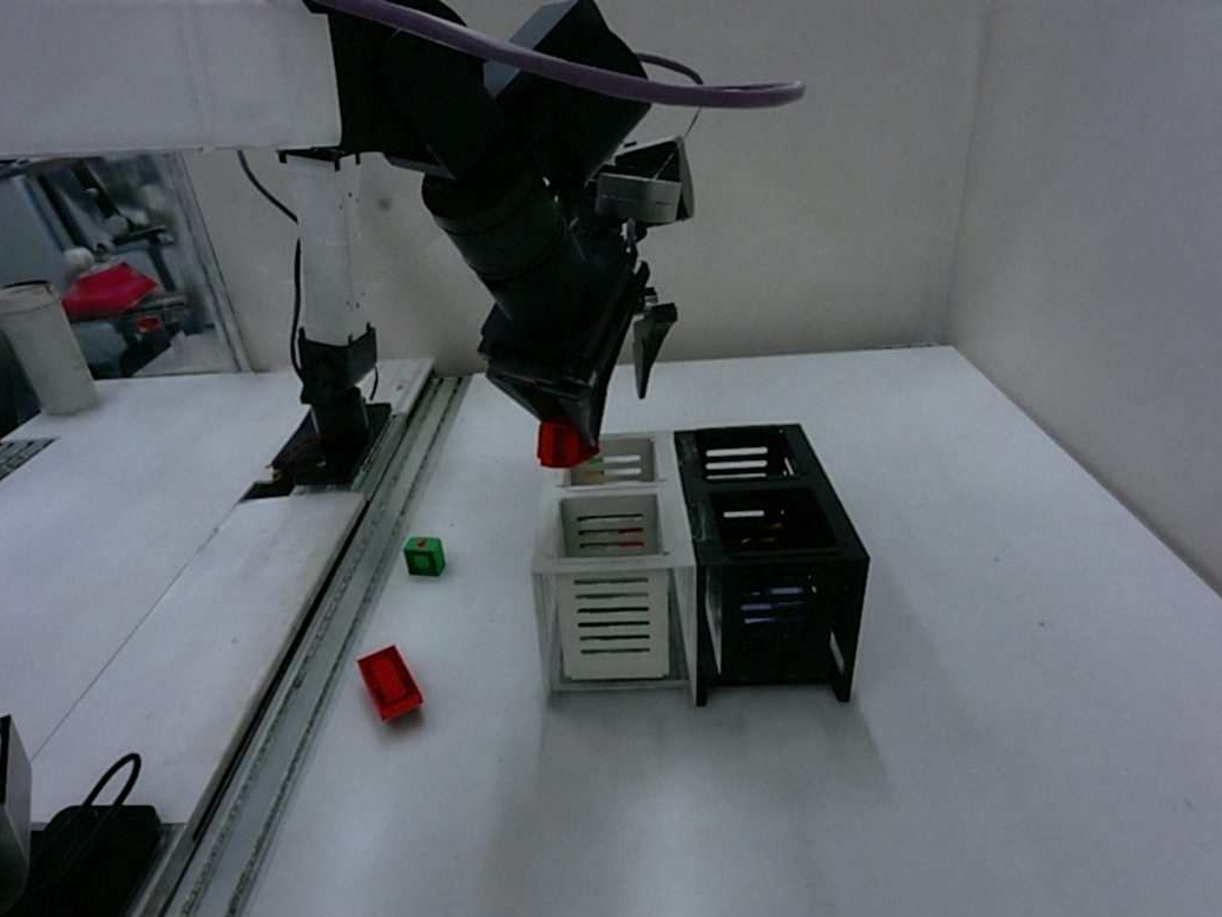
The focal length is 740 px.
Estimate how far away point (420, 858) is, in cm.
45.8
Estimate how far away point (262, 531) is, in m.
0.789
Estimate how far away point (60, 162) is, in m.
1.052
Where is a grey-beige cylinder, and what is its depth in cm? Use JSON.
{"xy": [65, 388], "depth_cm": 110.4}
